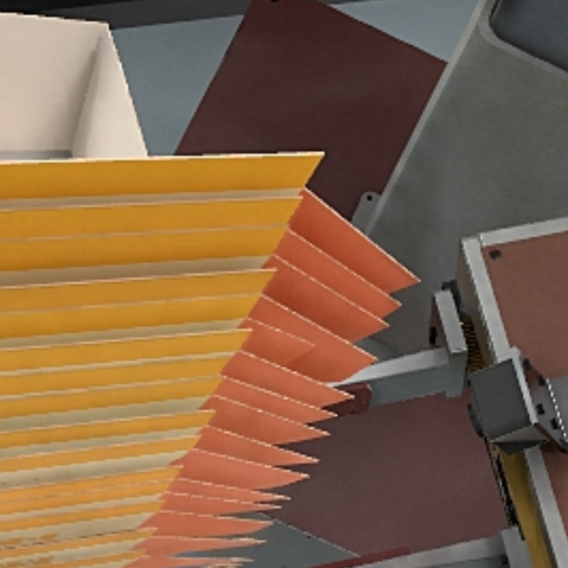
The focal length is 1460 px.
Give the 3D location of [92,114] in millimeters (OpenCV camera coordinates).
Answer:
(-61, -54, 485)

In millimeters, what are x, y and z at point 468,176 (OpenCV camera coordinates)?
(149, -87, 1175)

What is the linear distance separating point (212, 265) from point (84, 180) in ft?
0.165

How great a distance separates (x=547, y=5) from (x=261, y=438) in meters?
0.595

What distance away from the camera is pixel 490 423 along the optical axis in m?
0.454

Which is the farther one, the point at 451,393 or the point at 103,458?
the point at 451,393

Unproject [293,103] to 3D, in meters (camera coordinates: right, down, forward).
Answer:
(0.012, -0.198, 1.631)

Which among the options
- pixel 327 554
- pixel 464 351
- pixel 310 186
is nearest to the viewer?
pixel 464 351

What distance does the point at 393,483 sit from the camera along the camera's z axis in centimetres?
148.3

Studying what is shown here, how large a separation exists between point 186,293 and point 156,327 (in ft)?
0.062

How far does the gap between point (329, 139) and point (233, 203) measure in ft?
4.337

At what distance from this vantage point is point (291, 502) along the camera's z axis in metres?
1.459

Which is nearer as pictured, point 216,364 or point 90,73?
point 216,364

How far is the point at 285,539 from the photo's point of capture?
1.495m

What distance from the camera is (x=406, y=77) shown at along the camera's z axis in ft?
5.469

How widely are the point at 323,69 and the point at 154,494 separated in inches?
49.63

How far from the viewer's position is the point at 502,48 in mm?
1018

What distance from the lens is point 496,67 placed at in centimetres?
103.7

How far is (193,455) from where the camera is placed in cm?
41.3

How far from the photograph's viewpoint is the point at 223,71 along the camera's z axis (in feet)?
5.354

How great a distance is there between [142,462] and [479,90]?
710 mm

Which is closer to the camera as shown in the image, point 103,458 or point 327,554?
point 103,458

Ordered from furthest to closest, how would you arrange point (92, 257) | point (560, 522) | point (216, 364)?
point (560, 522) → point (216, 364) → point (92, 257)
